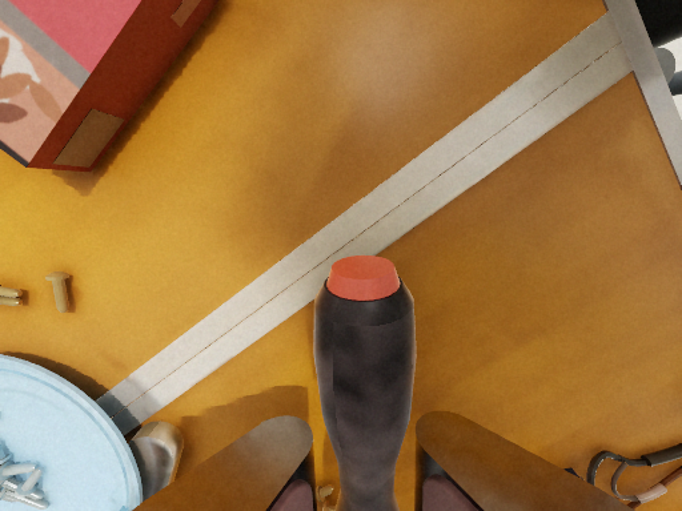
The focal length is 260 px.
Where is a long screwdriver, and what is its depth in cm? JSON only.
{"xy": [369, 361], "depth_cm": 5.3}
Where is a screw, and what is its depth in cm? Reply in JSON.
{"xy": [8, 493], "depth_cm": 12.6}
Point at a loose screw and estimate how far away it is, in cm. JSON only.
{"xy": [53, 277], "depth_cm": 10.5}
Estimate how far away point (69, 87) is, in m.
0.075
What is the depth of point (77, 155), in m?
0.090
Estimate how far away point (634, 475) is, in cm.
14.3
